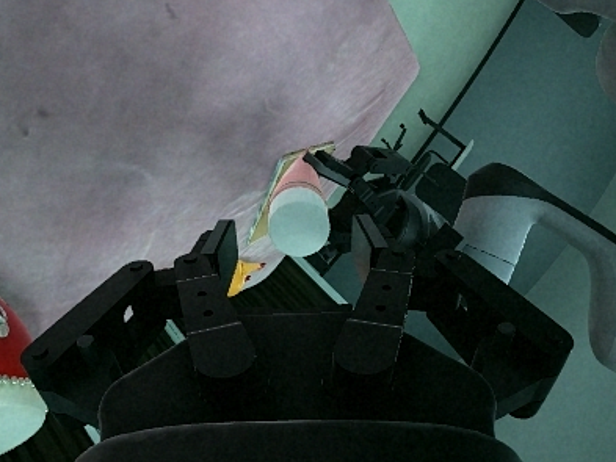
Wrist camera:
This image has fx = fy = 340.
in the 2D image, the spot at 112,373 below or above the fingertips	below
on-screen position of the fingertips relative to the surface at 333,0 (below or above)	below
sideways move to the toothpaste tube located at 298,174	0.1 inches right
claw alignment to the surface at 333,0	1.9 inches right, then 7.0 inches up
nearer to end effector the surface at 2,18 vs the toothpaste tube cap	the toothpaste tube cap
